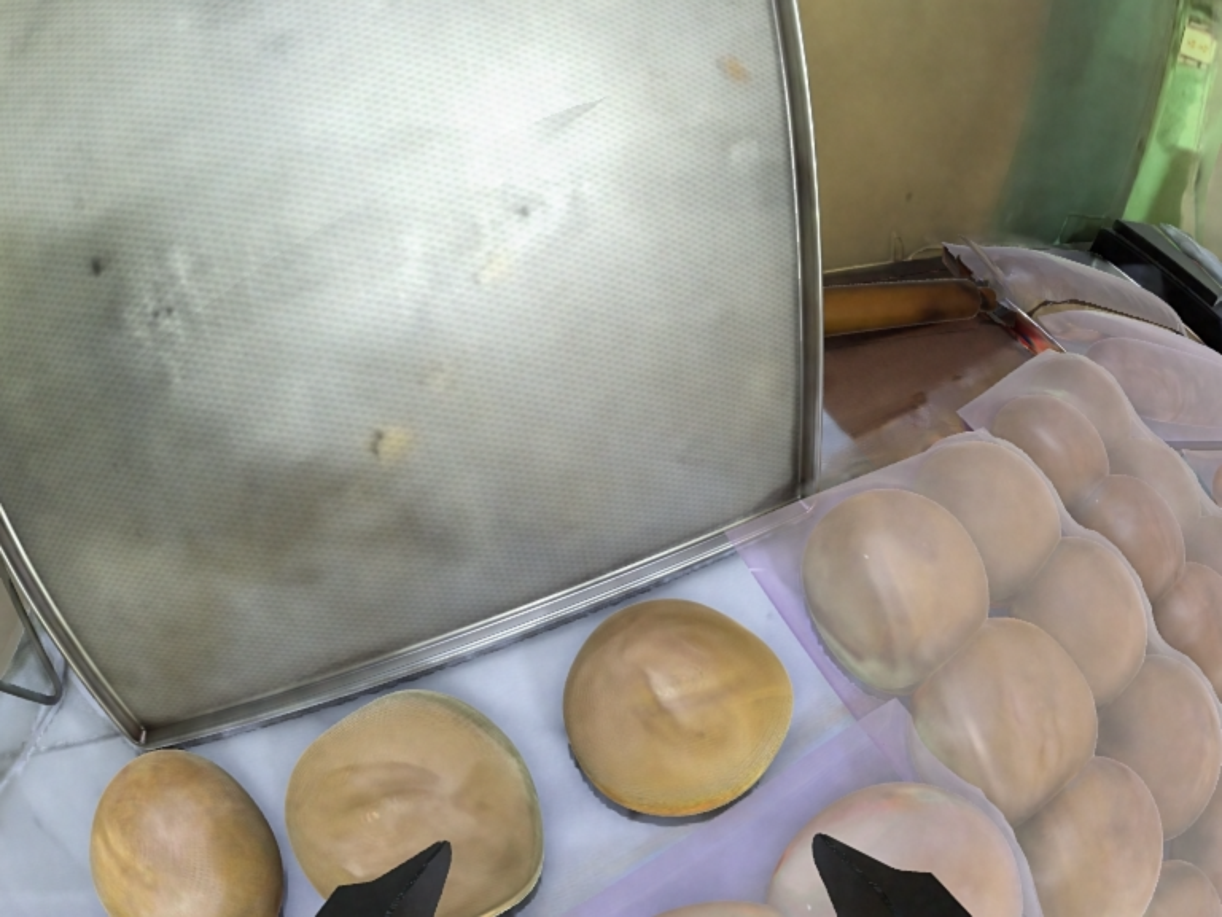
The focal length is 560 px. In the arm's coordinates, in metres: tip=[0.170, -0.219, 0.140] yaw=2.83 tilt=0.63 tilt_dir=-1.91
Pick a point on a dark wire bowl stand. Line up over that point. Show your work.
Dark wire bowl stand: at (21, 691)
Spot straight below the gripper: (615, 856)
Offset right in the picture ~ -0.369 m
Offset up in the picture ~ 0.011 m
Picture right, in the arm's axes = (cos(yaw), sin(yaw)) = (cos(2.83), sin(2.83)) = (-0.952, 0.307)
Picture up, in the arm's axes = (-sin(yaw), cos(yaw)) = (-0.307, -0.952)
Move = offset right * picture right + offset up * picture up = -0.369 * (-0.952, 0.307) + 0.011 * (-0.307, -0.952) = (0.348, -0.124) m
Goal = tip + move = (0.170, -0.219) + (0.348, -0.124) = (0.518, -0.343) m
Distance to move = sqrt(0.348**2 + (-0.124)**2) = 0.369 m
Lined up to begin with (within 0.02 m)? 0.369 >= 0.02, so no
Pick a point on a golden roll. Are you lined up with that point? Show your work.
Golden roll: at (696, 677)
Spot straight below the gripper: (615, 856)
Offset right in the picture ~ 0.034 m
Offset up in the picture ~ 0.077 m
Picture right, in the arm's axes = (cos(yaw), sin(yaw)) = (cos(2.83), sin(2.83)) = (-0.952, 0.307)
Picture up, in the arm's axes = (-sin(yaw), cos(yaw)) = (-0.307, -0.952)
Move = offset right * picture right + offset up * picture up = 0.034 * (-0.952, 0.307) + 0.077 * (-0.307, -0.952) = (-0.056, -0.063) m
Goal = tip + move = (0.170, -0.219) + (-0.056, -0.063) = (0.114, -0.282) m
Distance to move = sqrt((-0.056)**2 + (-0.063)**2) = 0.084 m
Lined up (within 0.02 m)? 0.084 >= 0.02, so no
